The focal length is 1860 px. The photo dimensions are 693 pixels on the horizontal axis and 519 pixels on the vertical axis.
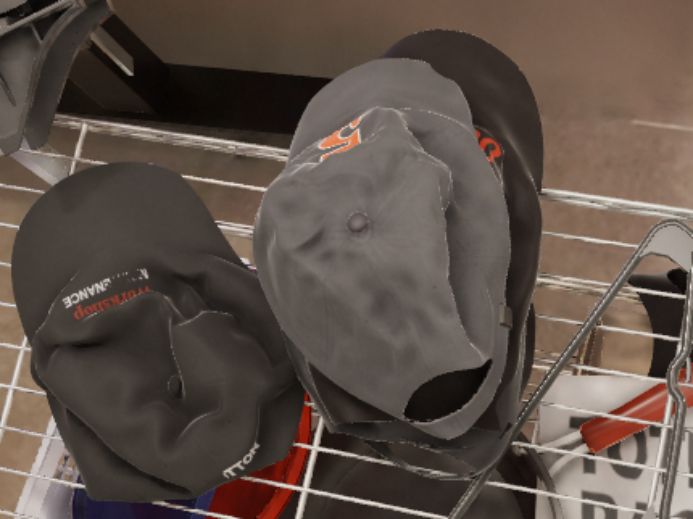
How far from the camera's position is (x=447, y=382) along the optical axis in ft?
4.02

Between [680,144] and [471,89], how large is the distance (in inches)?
42.64

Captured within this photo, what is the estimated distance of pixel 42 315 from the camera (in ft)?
4.55

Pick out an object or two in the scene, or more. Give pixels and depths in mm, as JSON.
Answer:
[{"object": "dark gray baseball cap", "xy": [387, 179], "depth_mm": 1179}]

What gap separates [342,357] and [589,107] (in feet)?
4.05

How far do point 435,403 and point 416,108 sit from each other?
0.20 m

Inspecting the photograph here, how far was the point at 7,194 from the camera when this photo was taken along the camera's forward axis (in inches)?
100.38

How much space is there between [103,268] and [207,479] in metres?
0.18

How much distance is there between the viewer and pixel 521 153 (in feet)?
4.25

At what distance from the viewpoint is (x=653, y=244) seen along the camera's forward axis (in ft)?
4.22

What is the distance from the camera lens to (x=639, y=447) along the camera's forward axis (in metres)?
1.53

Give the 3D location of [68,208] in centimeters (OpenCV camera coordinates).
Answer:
(-20.5, -3.8, 139.0)

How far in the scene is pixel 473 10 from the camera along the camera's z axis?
8.030 feet

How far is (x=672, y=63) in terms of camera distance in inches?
92.98

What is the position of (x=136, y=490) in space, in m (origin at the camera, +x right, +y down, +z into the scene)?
(-0.148, 0.163, 1.326)
